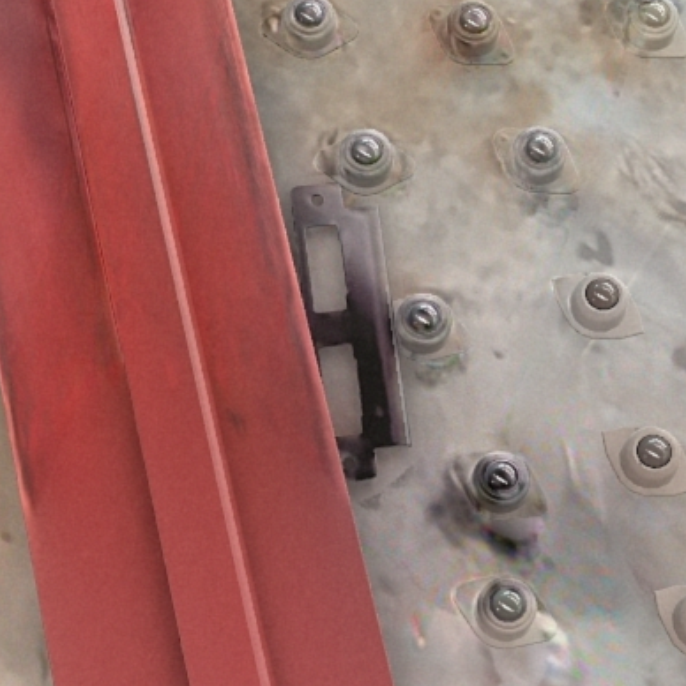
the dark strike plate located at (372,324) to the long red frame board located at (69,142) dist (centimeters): 15
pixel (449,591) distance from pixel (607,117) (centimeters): 24
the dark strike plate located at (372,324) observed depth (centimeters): 82
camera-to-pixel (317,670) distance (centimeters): 73
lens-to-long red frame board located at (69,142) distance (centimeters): 81
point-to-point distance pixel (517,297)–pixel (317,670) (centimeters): 20
